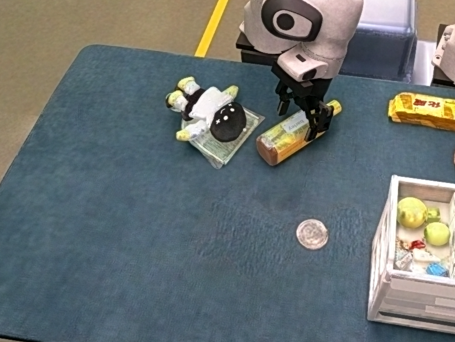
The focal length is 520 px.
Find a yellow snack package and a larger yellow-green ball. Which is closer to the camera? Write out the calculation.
Yellow snack package: at (435, 115), depth ≈ 114.5 cm
Larger yellow-green ball: at (415, 214), depth ≈ 78.5 cm
Depths: 78.5 < 114.5
Closer to the camera: larger yellow-green ball
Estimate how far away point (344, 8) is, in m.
0.903
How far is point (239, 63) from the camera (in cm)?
130.1
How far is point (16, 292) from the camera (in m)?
0.949
